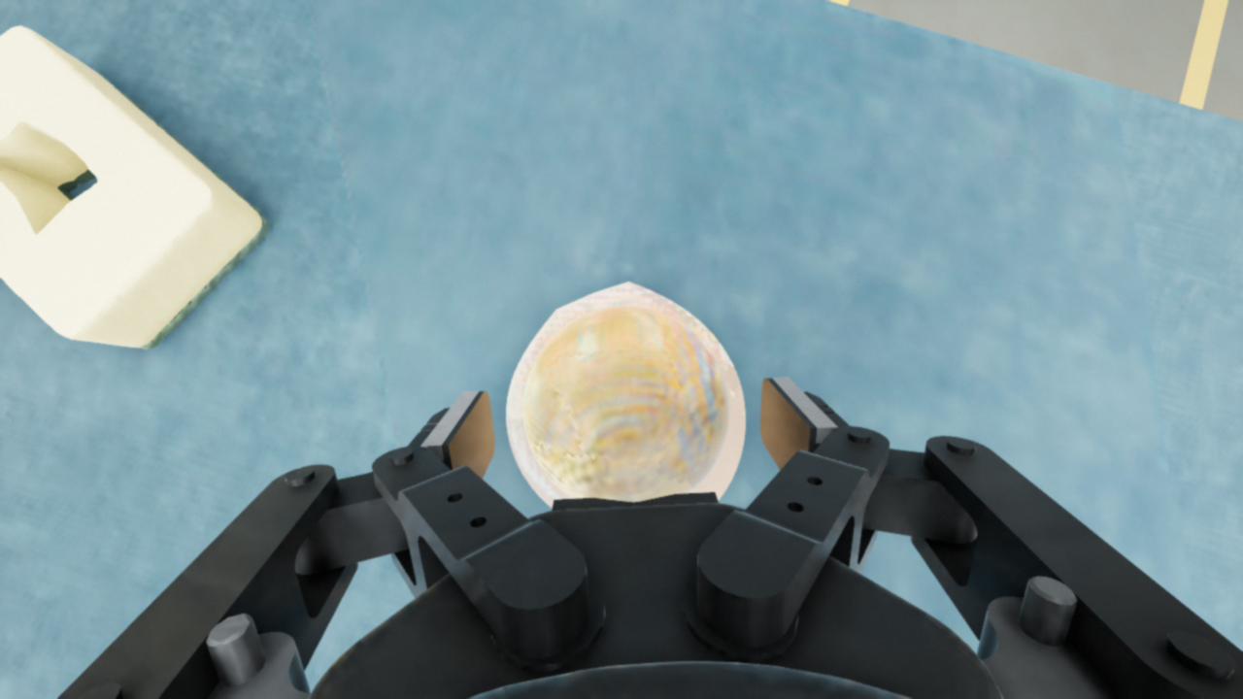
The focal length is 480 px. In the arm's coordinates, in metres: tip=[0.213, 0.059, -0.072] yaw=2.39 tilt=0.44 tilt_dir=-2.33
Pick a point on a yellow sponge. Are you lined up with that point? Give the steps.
Yellow sponge: pixel (81, 256)
Where the gripper would land: (625, 406)
Offset right in the picture ≈ -0.186 m
Offset up in the picture ≈ 0.060 m
Picture right, in the arm's axes = (cos(yaw), sin(yaw)) = (cos(2.39), sin(2.39)) = (-0.731, 0.683)
Picture up, in the arm's axes = (-sin(yaw), cos(yaw)) = (-0.683, -0.731)
Move = offset right * picture right + offset up * picture up = -0.186 * (-0.731, 0.683) + 0.060 * (-0.683, -0.731) = (0.095, -0.171) m
New position = tip + move = (0.213, 0.059) + (0.095, -0.171) = (0.308, -0.112) m
Distance to move = sqrt(0.095^2 + (-0.171)^2) = 0.196 m
Lined up (within 0.02 m)? 0.196 >= 0.02, so no
